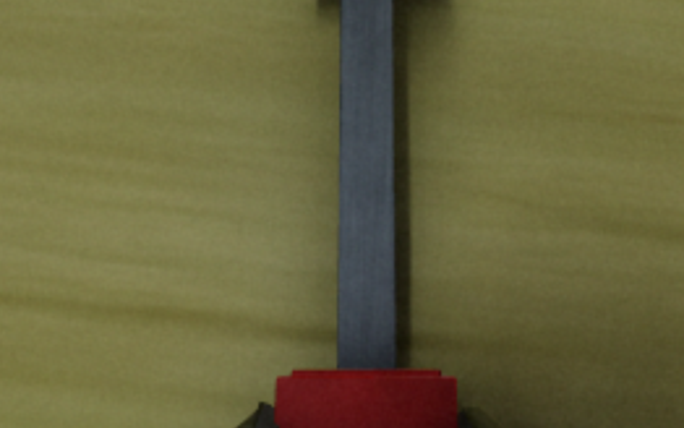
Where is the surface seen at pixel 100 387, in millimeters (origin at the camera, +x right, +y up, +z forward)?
(-49, -35, 134)

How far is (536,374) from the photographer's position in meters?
0.128

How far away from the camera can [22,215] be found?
144mm

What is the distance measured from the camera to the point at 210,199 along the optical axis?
5.58 inches

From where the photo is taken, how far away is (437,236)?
5.35 inches

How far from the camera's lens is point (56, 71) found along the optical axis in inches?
5.98

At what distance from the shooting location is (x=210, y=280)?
13.7cm

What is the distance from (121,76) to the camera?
15.0 cm

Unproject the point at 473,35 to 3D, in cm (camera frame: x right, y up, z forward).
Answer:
(3.0, 4.0, 14.6)

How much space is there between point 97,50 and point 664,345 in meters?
0.137

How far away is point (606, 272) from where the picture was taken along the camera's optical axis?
131 mm

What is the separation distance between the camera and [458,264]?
134mm

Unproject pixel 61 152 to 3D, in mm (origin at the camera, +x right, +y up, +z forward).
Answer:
(-61, 13, 147)
